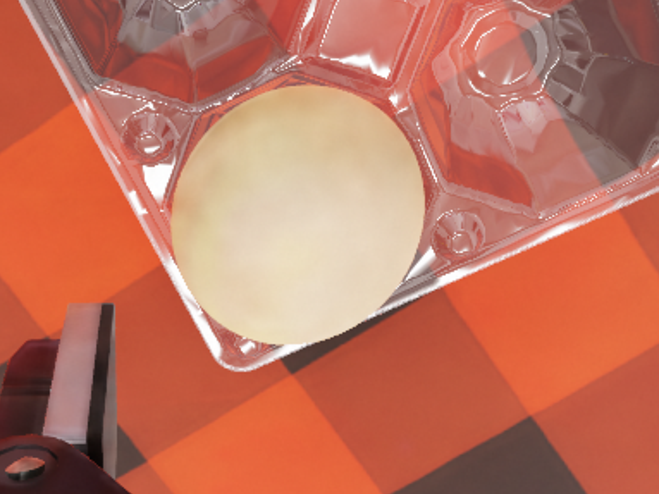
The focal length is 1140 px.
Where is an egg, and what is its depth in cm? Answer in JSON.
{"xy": [315, 221], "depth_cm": 18.0}
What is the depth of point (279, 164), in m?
0.185
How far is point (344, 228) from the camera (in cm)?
18.0
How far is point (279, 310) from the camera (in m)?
0.183
